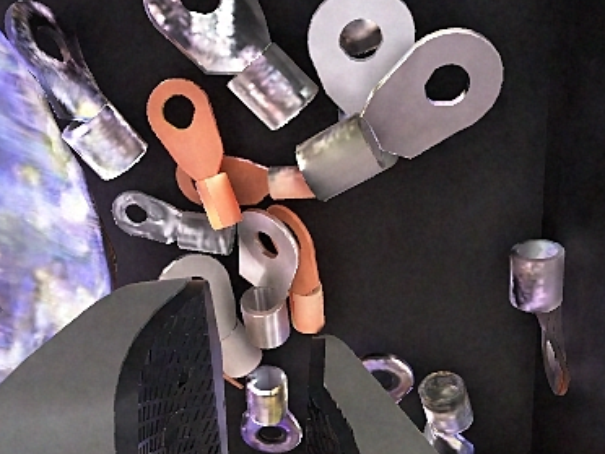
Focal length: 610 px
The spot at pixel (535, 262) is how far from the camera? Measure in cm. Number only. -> 15.5
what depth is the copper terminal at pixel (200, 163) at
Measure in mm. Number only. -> 153
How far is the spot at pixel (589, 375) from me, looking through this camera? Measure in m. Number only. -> 0.157
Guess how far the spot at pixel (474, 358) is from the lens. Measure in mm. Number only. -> 192
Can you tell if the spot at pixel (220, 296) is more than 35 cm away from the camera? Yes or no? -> No.
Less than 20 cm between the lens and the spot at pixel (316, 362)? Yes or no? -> Yes.
